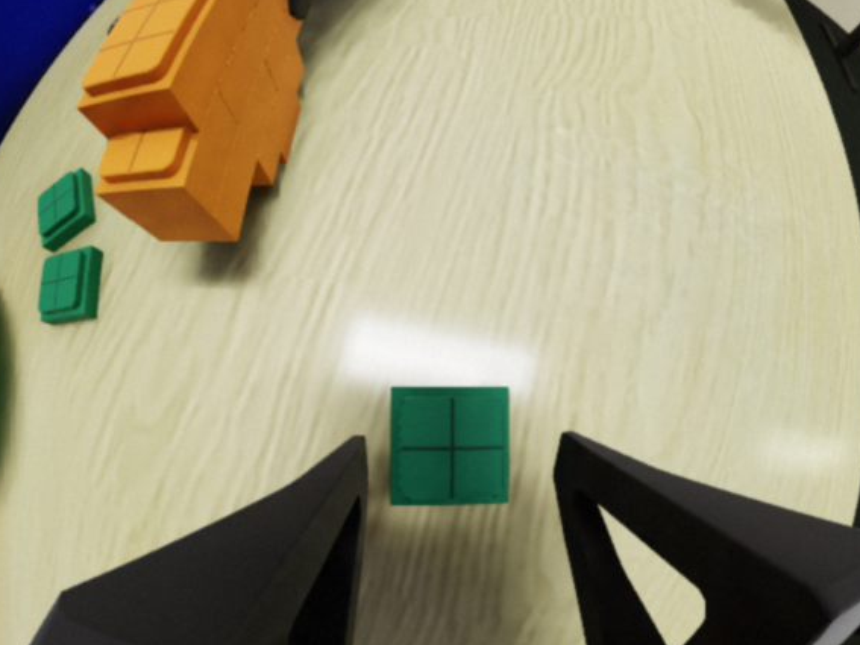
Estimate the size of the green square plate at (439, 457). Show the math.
Actual span ~ 3.2 cm
Edges: (389, 446), (509, 446)
Span in the image = 509 - 389 = 120 px
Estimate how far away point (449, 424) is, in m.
0.10
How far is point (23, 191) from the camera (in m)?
0.16
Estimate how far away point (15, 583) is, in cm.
12.6
